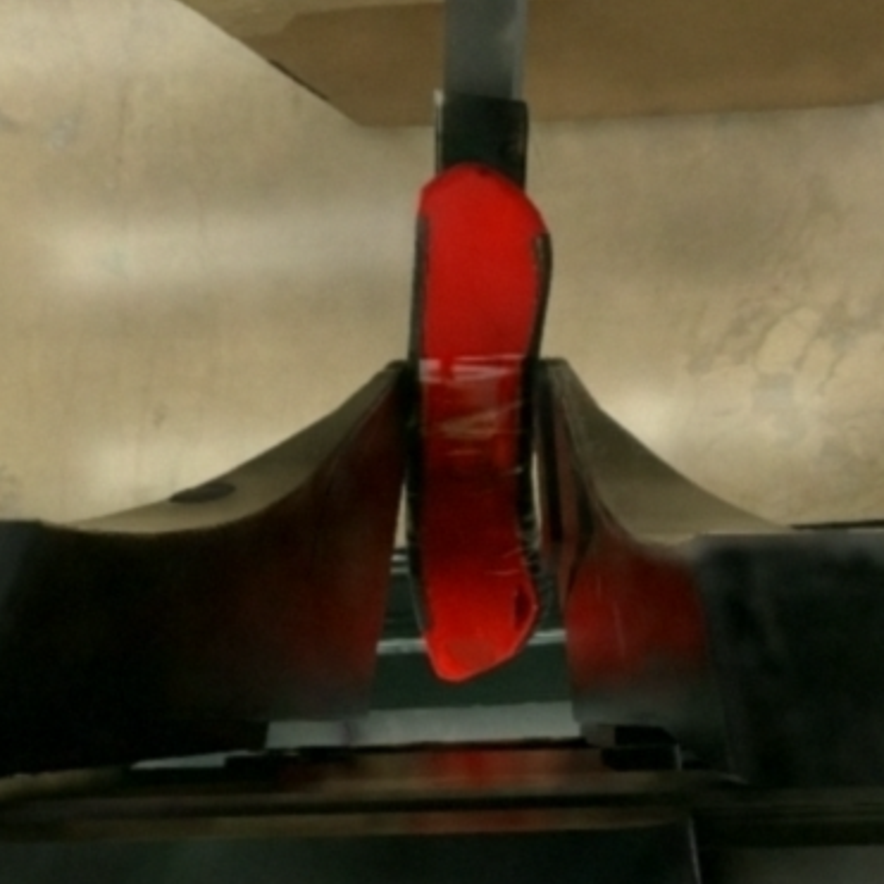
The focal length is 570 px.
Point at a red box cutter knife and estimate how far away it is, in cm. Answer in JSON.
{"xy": [472, 565], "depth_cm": 15.4}
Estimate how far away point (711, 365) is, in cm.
32.5
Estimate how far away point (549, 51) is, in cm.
18.4
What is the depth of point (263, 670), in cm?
6.6
